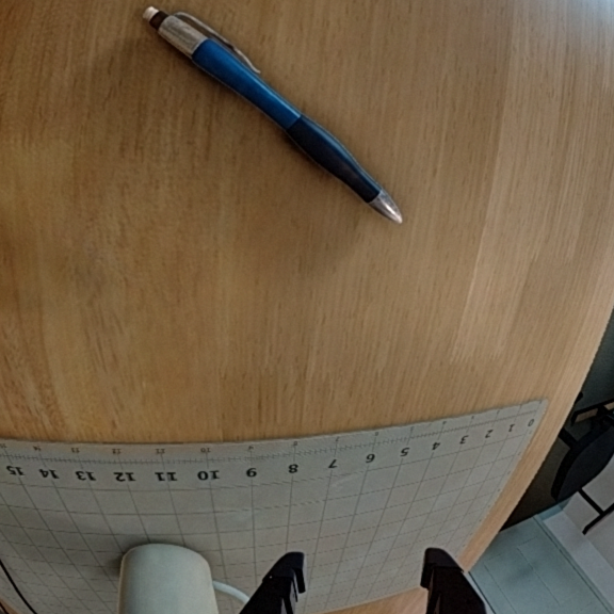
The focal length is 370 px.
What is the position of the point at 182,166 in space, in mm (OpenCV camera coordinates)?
(-50, -55, 135)

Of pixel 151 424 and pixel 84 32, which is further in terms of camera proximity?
pixel 151 424

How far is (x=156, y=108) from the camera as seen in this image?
0.123 meters

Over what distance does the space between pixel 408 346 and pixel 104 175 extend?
0.170 m

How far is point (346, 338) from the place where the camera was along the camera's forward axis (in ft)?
0.606

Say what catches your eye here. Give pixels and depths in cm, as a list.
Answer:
- blue pen (339, 162): 13.7 cm

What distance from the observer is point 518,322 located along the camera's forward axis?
0.213 m

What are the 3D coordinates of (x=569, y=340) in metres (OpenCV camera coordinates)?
(0.203, 0.025, 0.238)

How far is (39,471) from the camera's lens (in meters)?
0.168

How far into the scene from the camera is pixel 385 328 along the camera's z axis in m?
0.188

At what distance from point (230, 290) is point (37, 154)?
105 millimetres

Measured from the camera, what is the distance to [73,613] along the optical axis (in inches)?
9.42

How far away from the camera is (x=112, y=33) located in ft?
0.344

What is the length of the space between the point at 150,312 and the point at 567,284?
0.256 meters

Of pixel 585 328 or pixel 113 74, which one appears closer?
pixel 113 74

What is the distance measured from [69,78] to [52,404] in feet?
0.502

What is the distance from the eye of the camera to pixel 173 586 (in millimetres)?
180

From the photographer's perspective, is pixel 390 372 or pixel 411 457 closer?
pixel 390 372
